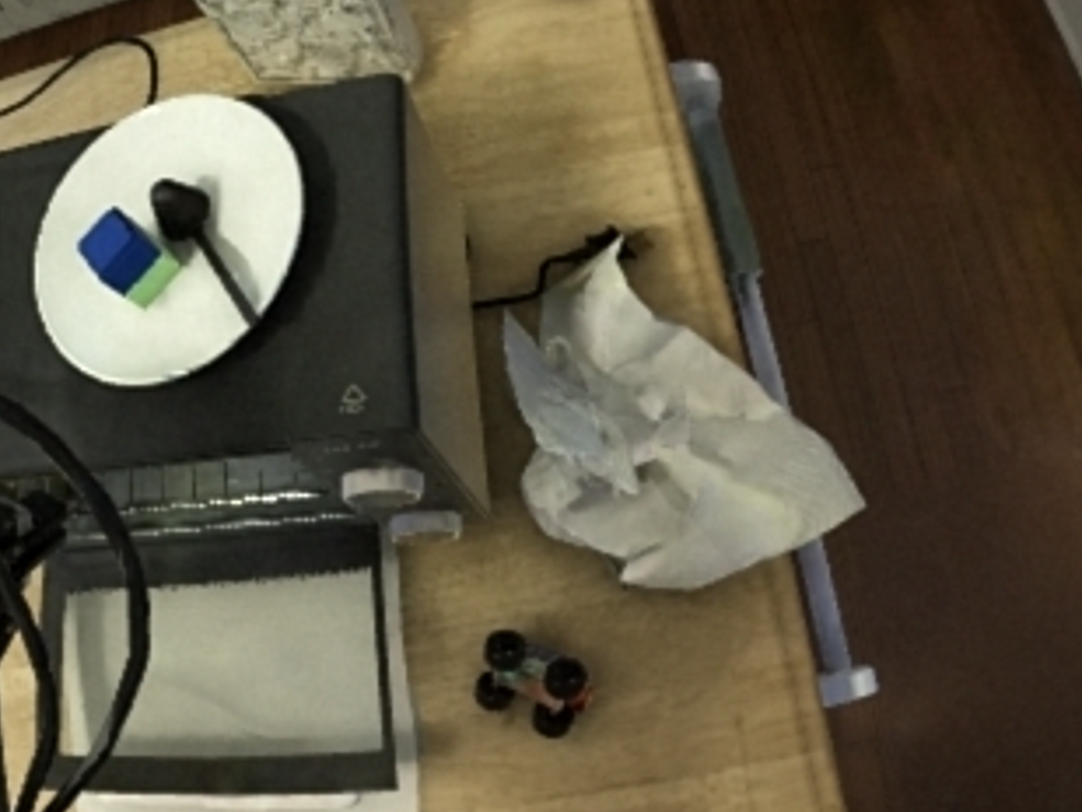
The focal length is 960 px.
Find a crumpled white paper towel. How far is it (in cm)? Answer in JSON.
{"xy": [695, 428], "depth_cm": 61.5}
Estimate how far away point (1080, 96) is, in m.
1.75
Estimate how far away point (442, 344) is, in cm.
55.4
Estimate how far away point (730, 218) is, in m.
0.81
